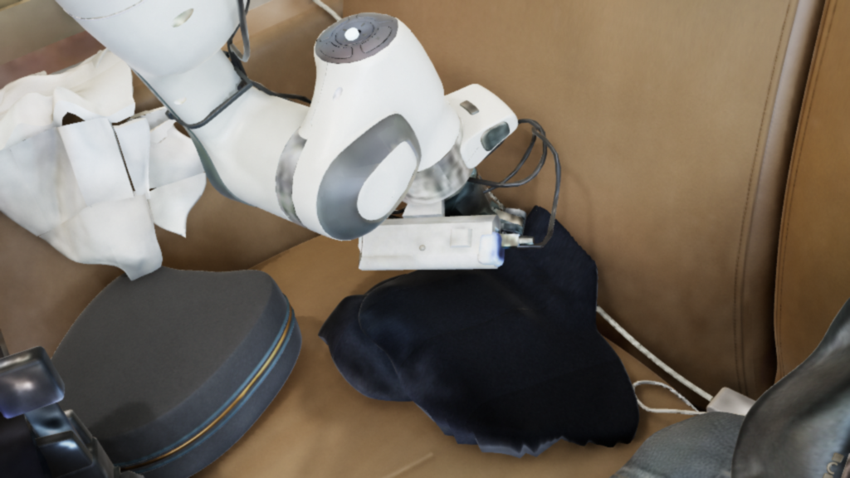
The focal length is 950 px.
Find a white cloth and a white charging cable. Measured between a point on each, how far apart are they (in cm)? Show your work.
White cloth: pixel (70, 192), depth ≈ 93.7 cm
White charging cable: pixel (664, 386), depth ≈ 87.7 cm
Offset across the image ≈ 60.1 cm
Depth offset = 93.7 - 87.7 = 6.0 cm
Distance = √(offset across the image² + depth offset²) = √(60.1² + 6.0²) = 60.4 cm
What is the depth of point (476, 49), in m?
0.937
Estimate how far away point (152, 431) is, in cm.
80.6
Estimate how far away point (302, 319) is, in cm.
101.0
